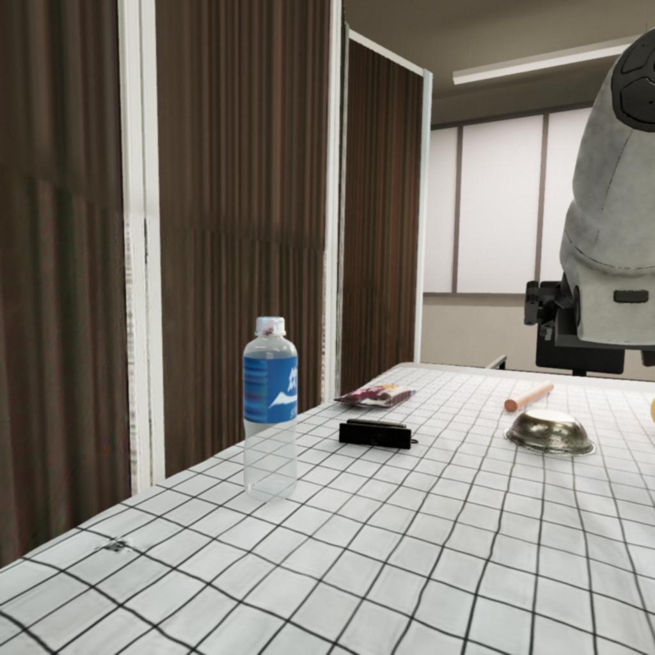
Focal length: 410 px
### the camera and pixel (x=0, y=563) less than 6 in apart?
no

### the camera and the steel bowl at pixel (x=555, y=440) less than 47 in apart?
yes

### the camera and the maroon snack bag at pixel (x=390, y=393) less than 80 in apart?
yes

### the camera and pixel (x=228, y=529) less than 30 in apart?
yes

### the camera and the clear water bottle at pixel (x=263, y=394) less than 30 in apart?
yes

### the camera and the black stapler at pixel (x=358, y=426) less than 20 in apart?
no

### Between pixel (x=370, y=465) and the wooden stick at pixel (x=512, y=406), how much farther out is the latter? Round it.
10 in

